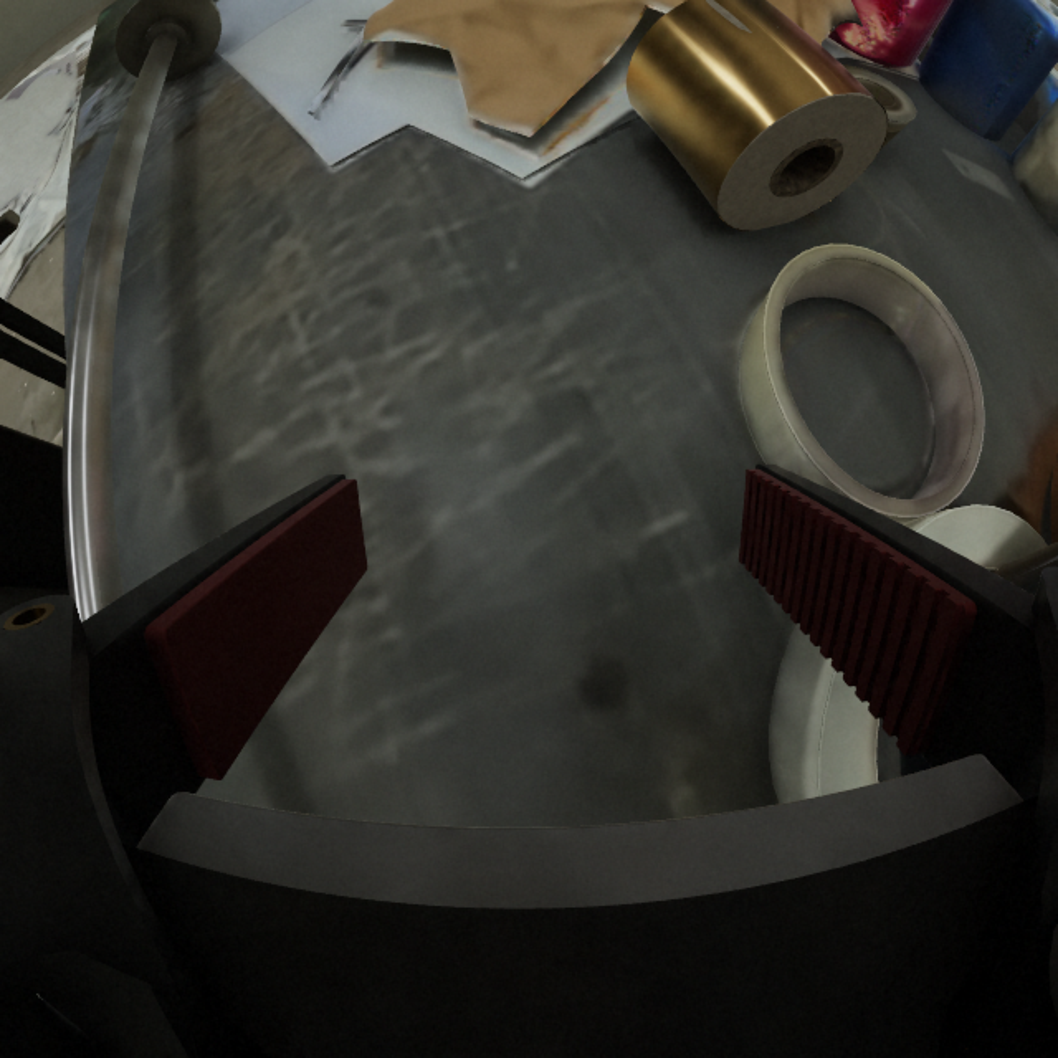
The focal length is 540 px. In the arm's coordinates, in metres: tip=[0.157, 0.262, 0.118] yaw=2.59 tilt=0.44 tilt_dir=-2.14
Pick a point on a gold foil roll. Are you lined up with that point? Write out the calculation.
Gold foil roll: at (749, 124)
Where the gripper would land: (548, 522)
Gap right in the picture ≈ 0.061 m
Gap up in the picture ≈ 0.107 m
Picture right, in the arm's axes = (cos(yaw), sin(yaw)) = (cos(2.59), sin(2.59)) = (-0.852, 0.524)
Picture up, in the arm's axes = (-sin(yaw), cos(yaw)) = (-0.524, -0.852)
Move = gap right × picture right + gap up × picture up = 0.061 × (-0.852, 0.524) + 0.107 × (-0.524, -0.852) = (-0.108, -0.059) m
Target = tip + move = (0.157, 0.262) + (-0.108, -0.059) = (0.049, 0.203) m
Length of the move = √((-0.108)² + (-0.059)²) = 0.123 m
Lined up (within 0.02 m)? 0.123 ≥ 0.02, so no
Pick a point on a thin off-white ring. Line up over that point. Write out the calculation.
Thin off-white ring: at (962, 442)
Where the gripper would land: (548, 522)
Gap right in the picture ≈ 0.144 m
Gap up in the picture ≈ 0.022 m
Picture right, in the arm's axes = (cos(yaw), sin(yaw)) = (cos(2.59), sin(2.59)) = (-0.852, 0.524)
Picture up, in the arm's axes = (-sin(yaw), cos(yaw)) = (-0.524, -0.852)
Move = gap right × picture right + gap up × picture up = 0.144 × (-0.852, 0.524) + 0.022 × (-0.524, -0.852) = (-0.134, 0.057) m
Target = tip + move = (0.157, 0.262) + (-0.134, 0.057) = (0.023, 0.319) m
Length of the move = √((-0.134)² + 0.057²) = 0.146 m
Lined up before moving (within 0.02 m)? 0.146 ≥ 0.02, so no
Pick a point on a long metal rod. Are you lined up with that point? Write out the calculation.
Long metal rod: at (184, 27)
Where the gripper would land: (548, 522)
Gap right in the picture ≈ -0.191 m
Gap up in the picture ≈ 0.280 m
Picture right, in the arm's axes = (cos(yaw), sin(yaw)) = (cos(2.59), sin(2.59)) = (-0.852, 0.524)
Picture up, in the arm's axes = (-sin(yaw), cos(yaw)) = (-0.524, -0.852)
Move = gap right × picture right + gap up × picture up = -0.191 × (-0.852, 0.524) + 0.280 × (-0.524, -0.852) = (0.016, -0.339) m
Target = tip + move = (0.157, 0.262) + (0.016, -0.339) = (0.173, -0.077) m
Length of the move = √(0.016² + (-0.339)²) = 0.339 m
Lined up (within 0.02 m)? 0.339 ≥ 0.02, so no
